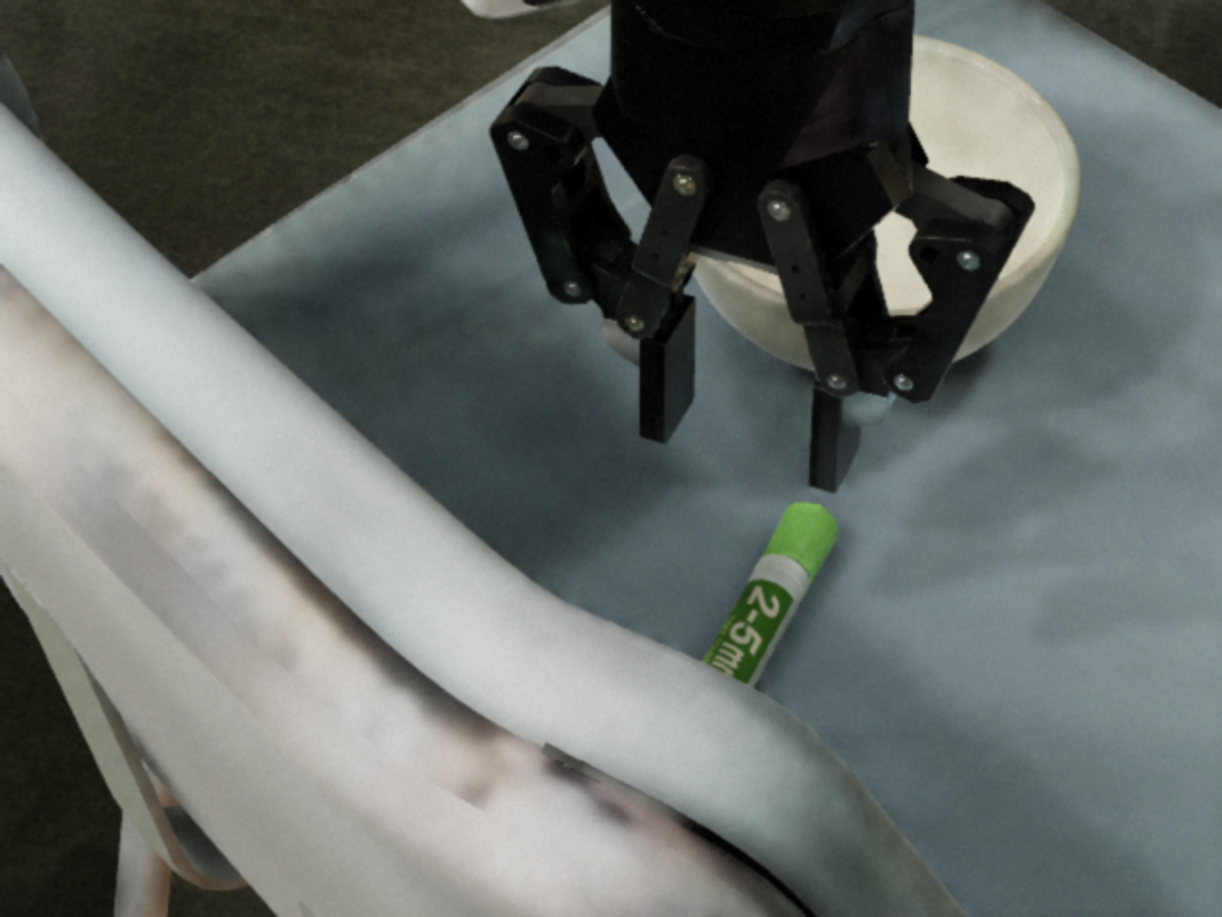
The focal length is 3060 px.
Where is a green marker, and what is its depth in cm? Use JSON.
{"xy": [772, 593], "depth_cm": 89.8}
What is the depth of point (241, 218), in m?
2.003
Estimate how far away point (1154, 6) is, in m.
2.154
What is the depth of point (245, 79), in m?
2.113
